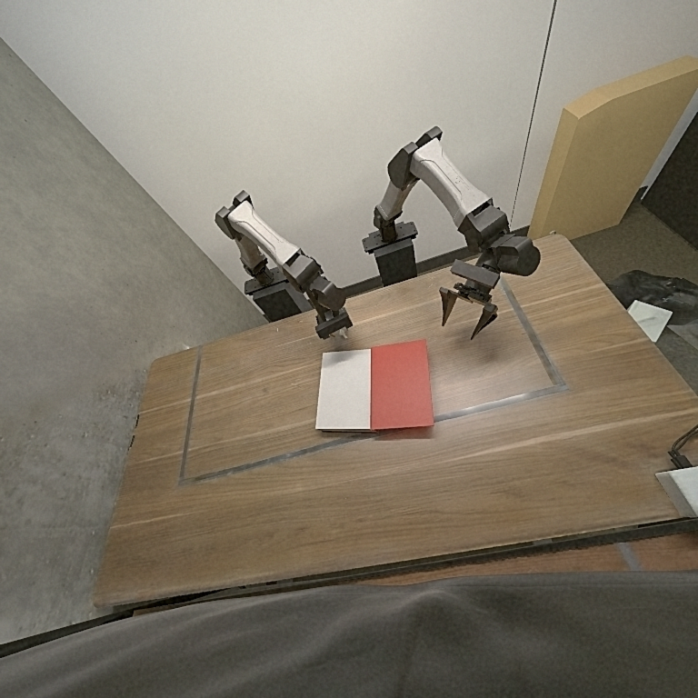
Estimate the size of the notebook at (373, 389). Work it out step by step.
Physical size ≈ 29.9 cm
Opposite edges: (318, 397), (429, 382)
Size in pixels = √((429 − 318)² + (397 − 382)²) = 112 px
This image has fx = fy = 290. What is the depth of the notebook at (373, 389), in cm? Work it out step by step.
Distance from the camera = focal length × physical size / size in pixels = 290 × 29.9 / 112 = 77.4 cm
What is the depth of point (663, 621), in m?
0.343
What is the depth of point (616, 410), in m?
0.619
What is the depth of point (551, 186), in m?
1.563
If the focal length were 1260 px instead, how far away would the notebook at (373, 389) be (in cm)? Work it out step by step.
Distance from the camera = focal length × physical size / size in pixels = 1260 × 29.9 / 112 = 336.4 cm
